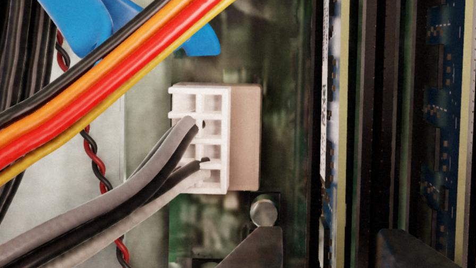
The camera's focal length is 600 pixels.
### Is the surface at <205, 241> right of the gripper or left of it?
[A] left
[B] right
A

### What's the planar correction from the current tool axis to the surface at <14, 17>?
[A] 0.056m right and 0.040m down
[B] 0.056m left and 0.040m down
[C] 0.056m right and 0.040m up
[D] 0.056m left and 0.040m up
D

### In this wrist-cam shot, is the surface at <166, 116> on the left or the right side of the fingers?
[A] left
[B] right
A

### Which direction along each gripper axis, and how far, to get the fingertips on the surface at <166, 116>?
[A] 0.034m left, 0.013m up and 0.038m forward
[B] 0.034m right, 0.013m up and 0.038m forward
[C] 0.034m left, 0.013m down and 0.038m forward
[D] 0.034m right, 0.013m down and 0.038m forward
A

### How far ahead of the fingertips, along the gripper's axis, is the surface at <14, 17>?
0.012m

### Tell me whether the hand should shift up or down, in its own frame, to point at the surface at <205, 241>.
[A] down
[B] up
A

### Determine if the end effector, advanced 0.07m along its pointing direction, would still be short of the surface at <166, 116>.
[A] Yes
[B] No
B

